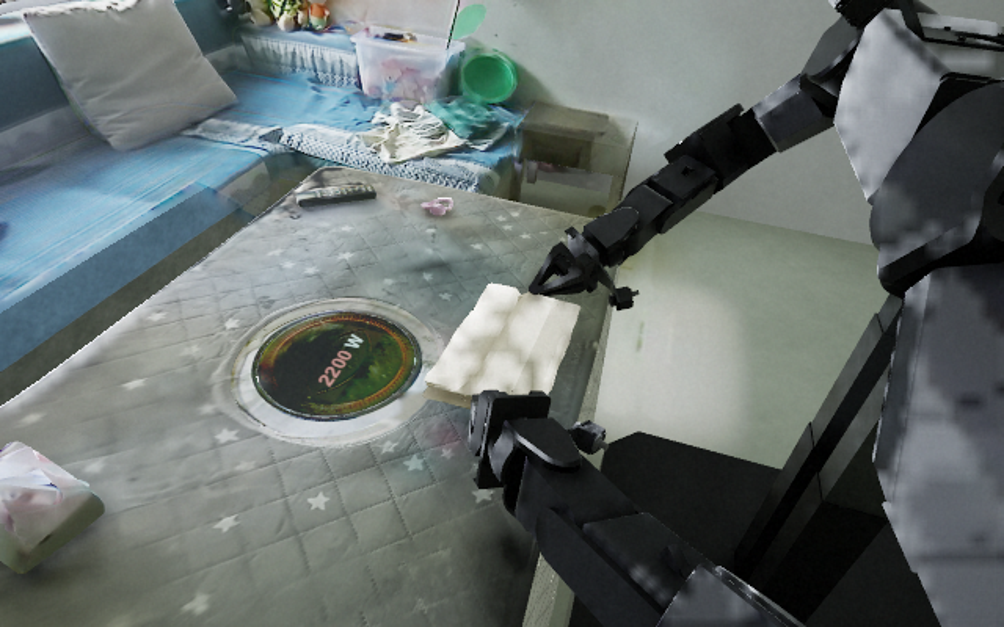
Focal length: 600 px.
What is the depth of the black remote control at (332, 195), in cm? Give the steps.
Real span ≈ 15.6 cm
Opposite edges: (296, 200), (376, 191)
Span in pixels = √((376 - 296)² + (200 - 191)²) = 81 px
Depth = focal length × real span / span in pixels = 600 × 15.6 / 81 = 115.6 cm
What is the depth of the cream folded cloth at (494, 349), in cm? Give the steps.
Real span ≈ 14.0 cm
Opposite edges: (451, 338), (558, 367)
Span in pixels = √((558 - 451)² + (367 - 338)²) = 111 px
Depth = focal length × real span / span in pixels = 600 × 14.0 / 111 = 75.7 cm
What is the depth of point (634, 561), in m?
0.40
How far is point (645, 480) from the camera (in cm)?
119.8
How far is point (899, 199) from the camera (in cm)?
41.5
